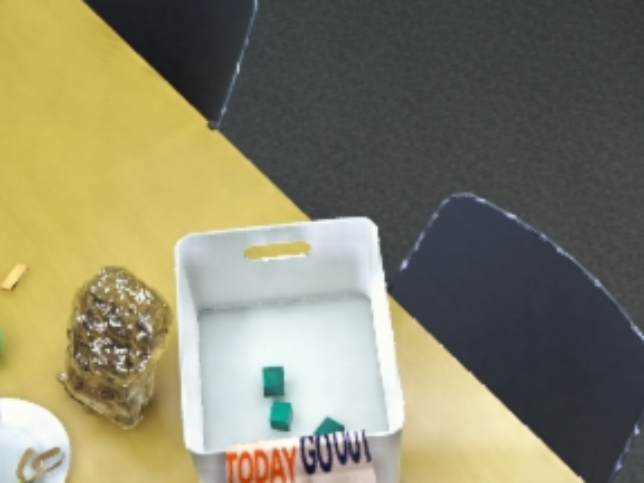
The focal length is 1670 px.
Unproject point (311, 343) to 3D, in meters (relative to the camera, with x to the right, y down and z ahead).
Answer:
(-0.015, 0.149, 2.443)

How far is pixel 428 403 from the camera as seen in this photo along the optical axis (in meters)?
2.365

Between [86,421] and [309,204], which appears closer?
[86,421]

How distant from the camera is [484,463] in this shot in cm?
229.3

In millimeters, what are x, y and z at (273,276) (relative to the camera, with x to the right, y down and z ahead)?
(-71, 51, 2458)

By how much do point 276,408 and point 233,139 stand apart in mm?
1884

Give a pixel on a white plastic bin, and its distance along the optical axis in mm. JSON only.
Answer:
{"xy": [334, 349], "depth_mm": 2433}

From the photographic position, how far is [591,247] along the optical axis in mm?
3866

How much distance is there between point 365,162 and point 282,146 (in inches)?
8.36

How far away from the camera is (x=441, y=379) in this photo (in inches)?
94.20

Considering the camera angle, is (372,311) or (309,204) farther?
(309,204)

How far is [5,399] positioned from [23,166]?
0.476 m

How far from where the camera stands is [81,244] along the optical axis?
2.596 metres

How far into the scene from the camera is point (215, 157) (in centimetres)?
270.6

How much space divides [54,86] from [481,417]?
0.977 metres

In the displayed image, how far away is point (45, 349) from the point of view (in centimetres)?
246.4

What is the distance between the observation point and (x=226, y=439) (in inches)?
92.07
